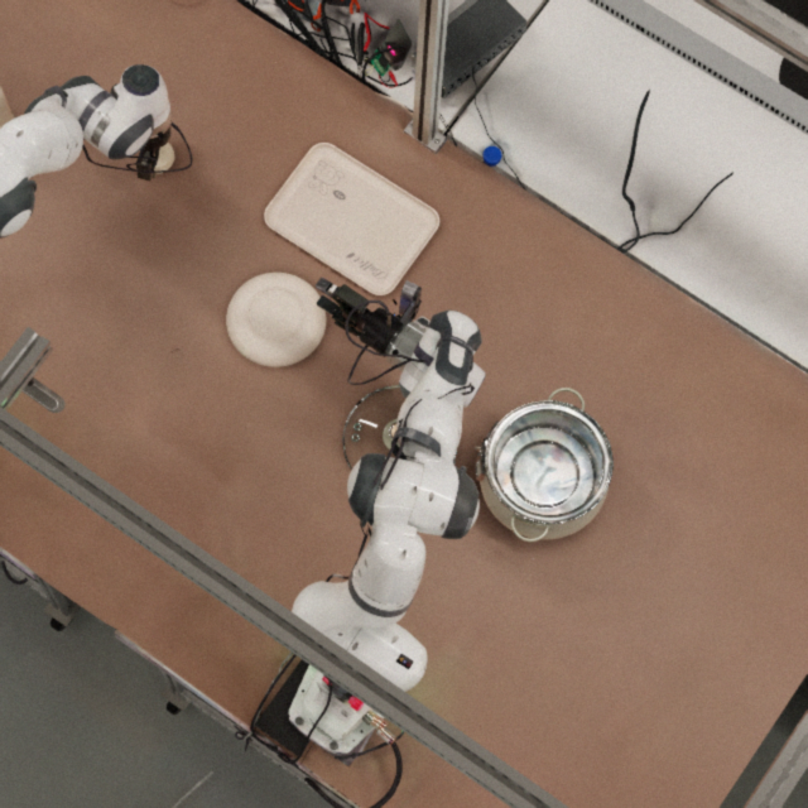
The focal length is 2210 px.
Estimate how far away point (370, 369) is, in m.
4.353
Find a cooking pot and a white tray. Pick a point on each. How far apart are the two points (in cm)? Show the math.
Cooking pot: at (557, 452), depth ~ 425.7 cm
White tray: at (370, 248), depth ~ 442.5 cm
Gap in the image plane ~ 54.3 cm
Depth gap = 442.5 - 425.7 = 16.8 cm
Total distance = sqrt(gap in the image plane**2 + depth gap**2) = sqrt(54.3**2 + 16.8**2) = 56.8 cm
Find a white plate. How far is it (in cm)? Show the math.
Position in the image: (279, 333)
Edge pixels: (226, 320), (325, 320)
Apparent span = 325 - 226 = 99 px
Actual span ~ 19.5 cm
Distance from the camera = focal length * actual span / apparent span = 2210 * 19.5 / 99 = 435.3 cm
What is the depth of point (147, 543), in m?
3.041
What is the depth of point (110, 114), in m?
4.112
